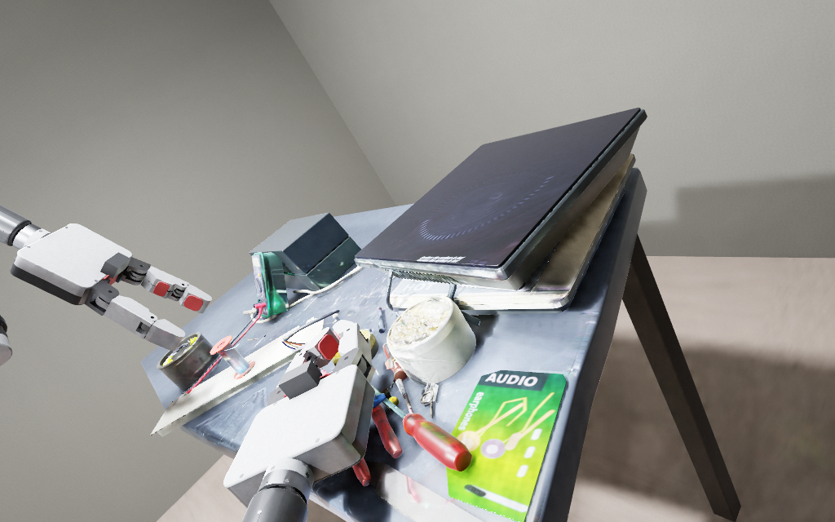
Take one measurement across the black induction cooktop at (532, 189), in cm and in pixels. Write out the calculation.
Actual span ≈ 35.7 cm
Edges: (427, 281), (623, 110)
Span in the image = √((623 - 427)² + (281 - 110)²) = 260 px
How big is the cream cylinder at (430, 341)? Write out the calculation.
Actual span ≈ 9.8 cm
Edges: (397, 363), (464, 319)
Span in the image = √((464 - 397)² + (363 - 319)²) = 80 px
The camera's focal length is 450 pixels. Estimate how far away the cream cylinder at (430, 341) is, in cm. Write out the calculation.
Distance from the camera = focal length · actual span / span in the image = 450 · 9.8 / 80 = 55.1 cm
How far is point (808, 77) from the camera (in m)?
1.185
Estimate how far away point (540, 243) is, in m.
0.498
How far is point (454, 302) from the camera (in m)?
0.591
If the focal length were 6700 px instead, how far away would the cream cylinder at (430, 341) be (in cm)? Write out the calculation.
Distance from the camera = focal length · actual span / span in the image = 6700 · 9.8 / 80 = 820.8 cm
